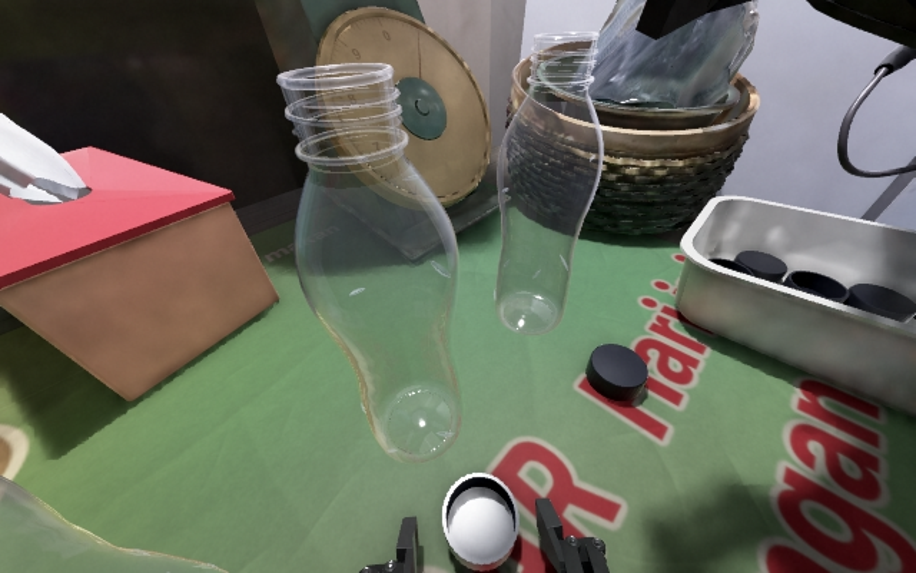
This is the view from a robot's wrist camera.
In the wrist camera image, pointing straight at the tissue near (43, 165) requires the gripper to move up.
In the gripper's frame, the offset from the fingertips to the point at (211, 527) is 15.1 cm to the left, 1.7 cm down and 2.4 cm forward.
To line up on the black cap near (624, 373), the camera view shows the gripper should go up.
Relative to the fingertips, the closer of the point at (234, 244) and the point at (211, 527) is the point at (211, 527).
